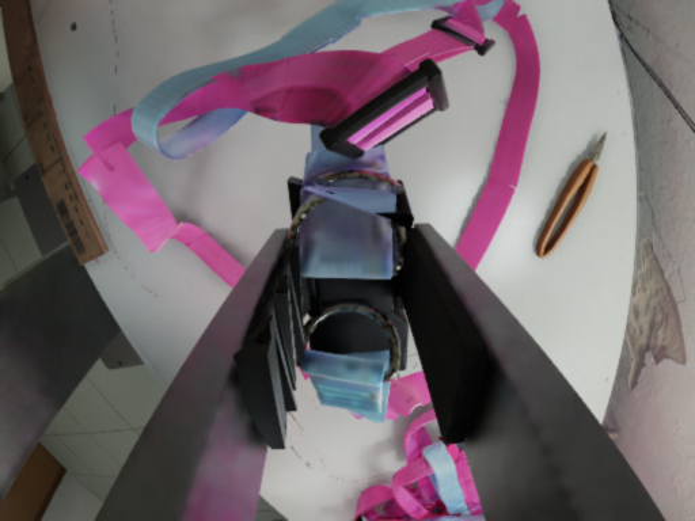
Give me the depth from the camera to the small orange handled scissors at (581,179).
0.191 metres
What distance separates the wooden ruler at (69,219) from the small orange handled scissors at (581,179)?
0.369 metres
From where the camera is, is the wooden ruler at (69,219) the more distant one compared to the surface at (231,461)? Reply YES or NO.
YES
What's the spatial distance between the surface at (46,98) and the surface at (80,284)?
0.277 metres
